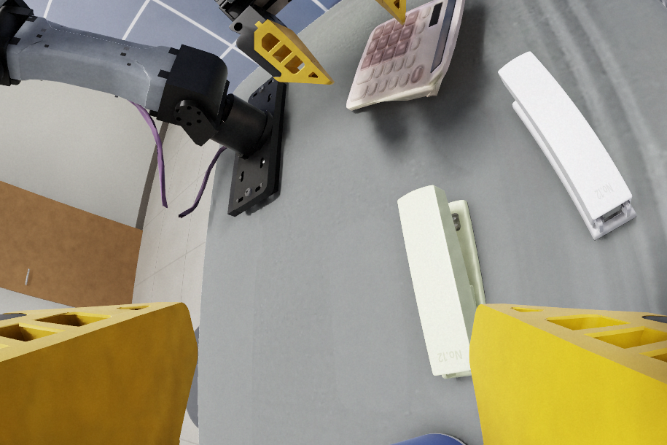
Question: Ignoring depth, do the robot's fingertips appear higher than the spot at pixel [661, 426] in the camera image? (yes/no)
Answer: Yes

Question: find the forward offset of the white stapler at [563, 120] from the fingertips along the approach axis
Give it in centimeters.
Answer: 13 cm

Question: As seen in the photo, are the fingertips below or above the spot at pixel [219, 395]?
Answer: Above

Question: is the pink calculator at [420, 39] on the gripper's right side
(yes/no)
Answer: Yes

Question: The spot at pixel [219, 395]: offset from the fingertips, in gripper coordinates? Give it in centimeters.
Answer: Left 15 cm, down 26 cm and forward 24 cm

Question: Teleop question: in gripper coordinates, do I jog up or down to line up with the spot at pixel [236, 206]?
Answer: Down

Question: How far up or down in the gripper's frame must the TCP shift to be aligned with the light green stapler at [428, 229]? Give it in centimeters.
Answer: Down 3 cm

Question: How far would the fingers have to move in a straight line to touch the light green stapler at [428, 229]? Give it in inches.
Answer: 6 in

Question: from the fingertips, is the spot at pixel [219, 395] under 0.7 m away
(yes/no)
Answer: Yes

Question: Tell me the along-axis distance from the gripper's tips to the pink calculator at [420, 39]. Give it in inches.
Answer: 11 in

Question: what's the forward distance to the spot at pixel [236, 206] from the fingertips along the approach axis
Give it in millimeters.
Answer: 355 mm

